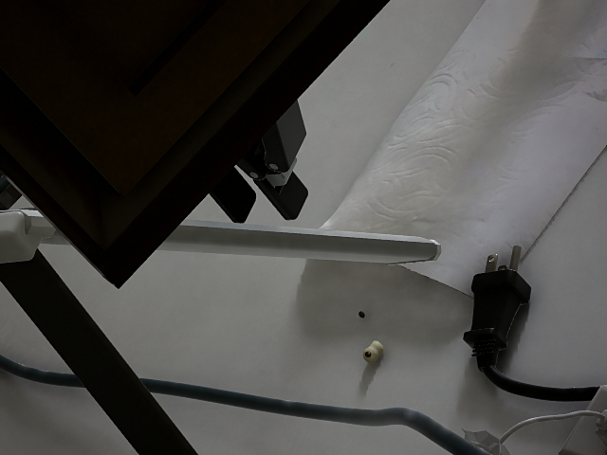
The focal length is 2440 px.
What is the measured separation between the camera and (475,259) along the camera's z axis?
1.38 meters

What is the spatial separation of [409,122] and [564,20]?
4.45 inches

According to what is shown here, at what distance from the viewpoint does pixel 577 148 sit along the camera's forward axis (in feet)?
4.61

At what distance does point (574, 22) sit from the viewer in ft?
4.84

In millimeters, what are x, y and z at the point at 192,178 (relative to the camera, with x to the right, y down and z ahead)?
(-35, -15, 765)

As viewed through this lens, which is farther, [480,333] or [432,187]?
[432,187]

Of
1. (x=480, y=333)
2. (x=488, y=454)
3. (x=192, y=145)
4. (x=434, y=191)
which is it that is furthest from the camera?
(x=434, y=191)

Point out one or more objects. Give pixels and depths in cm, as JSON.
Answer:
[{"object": "blue grey power cable", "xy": [473, 442], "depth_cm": 102.1}, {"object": "black power cord", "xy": [486, 334], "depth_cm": 132.9}]

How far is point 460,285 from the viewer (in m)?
1.37

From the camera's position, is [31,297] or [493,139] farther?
[493,139]

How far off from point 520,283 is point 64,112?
2.126 ft

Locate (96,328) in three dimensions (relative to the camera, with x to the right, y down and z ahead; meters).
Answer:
(-0.085, 0.042, 1.005)

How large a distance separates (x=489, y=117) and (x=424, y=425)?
17.10 inches

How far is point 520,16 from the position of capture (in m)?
1.51

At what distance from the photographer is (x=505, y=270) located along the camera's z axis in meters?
1.34

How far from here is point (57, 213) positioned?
0.75 meters

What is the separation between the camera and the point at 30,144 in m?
0.73

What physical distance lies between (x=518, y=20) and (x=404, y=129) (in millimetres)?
98
